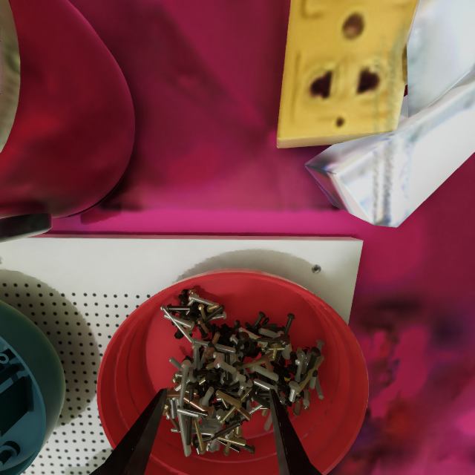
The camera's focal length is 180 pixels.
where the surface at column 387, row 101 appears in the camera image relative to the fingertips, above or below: above
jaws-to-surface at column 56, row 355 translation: left by 94 mm, up by 1 mm, forward by 20 mm
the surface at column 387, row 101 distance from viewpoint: 83 mm
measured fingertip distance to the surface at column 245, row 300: 43 mm
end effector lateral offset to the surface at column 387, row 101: right by 77 mm
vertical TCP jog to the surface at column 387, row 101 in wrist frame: up by 132 mm
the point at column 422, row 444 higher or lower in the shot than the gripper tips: lower
